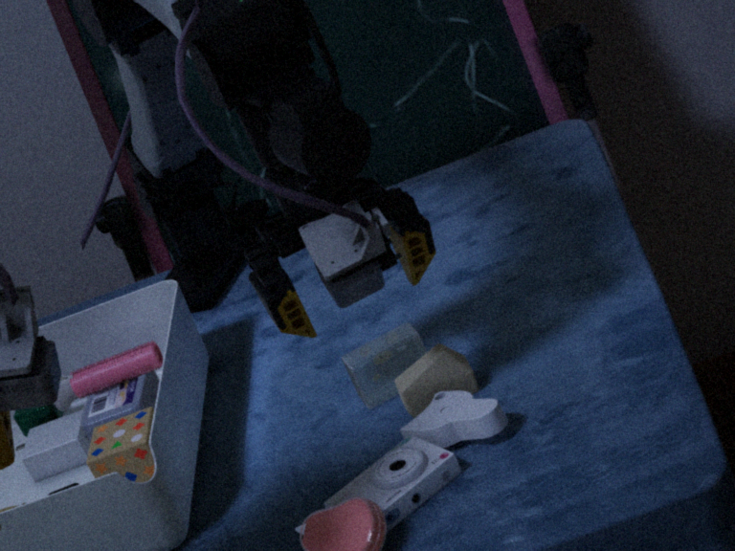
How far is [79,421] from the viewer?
143.9 cm

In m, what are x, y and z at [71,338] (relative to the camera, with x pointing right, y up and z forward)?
(-0.283, -0.060, 1.511)

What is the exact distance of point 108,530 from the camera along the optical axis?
123.3cm

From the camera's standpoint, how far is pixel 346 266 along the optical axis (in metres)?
1.187

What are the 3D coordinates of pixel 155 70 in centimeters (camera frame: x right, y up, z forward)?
(-19.6, 19.0, 145.9)

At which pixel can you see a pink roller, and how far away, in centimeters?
[94,384], 145.2 centimeters

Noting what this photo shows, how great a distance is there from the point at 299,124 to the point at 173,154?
0.452 m

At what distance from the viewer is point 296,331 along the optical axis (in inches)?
50.42

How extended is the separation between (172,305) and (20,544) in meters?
0.285

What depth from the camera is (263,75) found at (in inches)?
47.44

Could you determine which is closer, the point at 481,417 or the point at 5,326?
the point at 5,326

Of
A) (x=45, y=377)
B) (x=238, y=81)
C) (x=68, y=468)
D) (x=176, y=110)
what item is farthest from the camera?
(x=176, y=110)

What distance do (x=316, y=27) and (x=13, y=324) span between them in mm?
343

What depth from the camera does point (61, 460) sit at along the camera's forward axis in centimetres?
142.2

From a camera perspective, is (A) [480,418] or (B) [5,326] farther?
(A) [480,418]

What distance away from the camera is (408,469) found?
118.1 centimetres

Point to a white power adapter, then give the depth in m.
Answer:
(45, 444), 1.426 m

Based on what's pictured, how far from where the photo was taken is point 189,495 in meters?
1.292

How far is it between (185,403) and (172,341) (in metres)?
0.058
